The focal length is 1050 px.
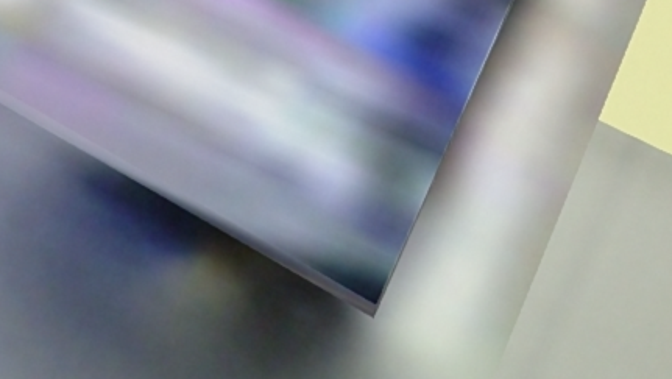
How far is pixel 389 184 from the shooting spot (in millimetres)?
191

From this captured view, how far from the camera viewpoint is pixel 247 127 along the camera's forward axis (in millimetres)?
194

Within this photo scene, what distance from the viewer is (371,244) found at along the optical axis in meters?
0.188

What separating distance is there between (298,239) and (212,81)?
0.034 metres

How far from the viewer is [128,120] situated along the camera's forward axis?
0.195 meters

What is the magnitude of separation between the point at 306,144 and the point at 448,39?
34 mm

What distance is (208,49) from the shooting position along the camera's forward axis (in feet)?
0.651

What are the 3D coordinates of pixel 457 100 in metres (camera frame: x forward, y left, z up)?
(0.195, -0.022, 0.016)

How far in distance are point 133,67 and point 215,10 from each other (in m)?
0.019

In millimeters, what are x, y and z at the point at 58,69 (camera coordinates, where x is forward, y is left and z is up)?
(198, 53, 23)

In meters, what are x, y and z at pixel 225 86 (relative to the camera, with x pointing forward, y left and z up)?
(0.196, 0.021, 0.019)

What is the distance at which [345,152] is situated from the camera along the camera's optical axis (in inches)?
7.59

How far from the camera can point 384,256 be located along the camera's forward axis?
0.187 metres

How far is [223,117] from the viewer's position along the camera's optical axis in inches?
7.67

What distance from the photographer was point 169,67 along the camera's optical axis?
19.8 centimetres

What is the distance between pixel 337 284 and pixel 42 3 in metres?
0.079

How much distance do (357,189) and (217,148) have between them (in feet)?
0.088

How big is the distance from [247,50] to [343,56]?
1.8cm
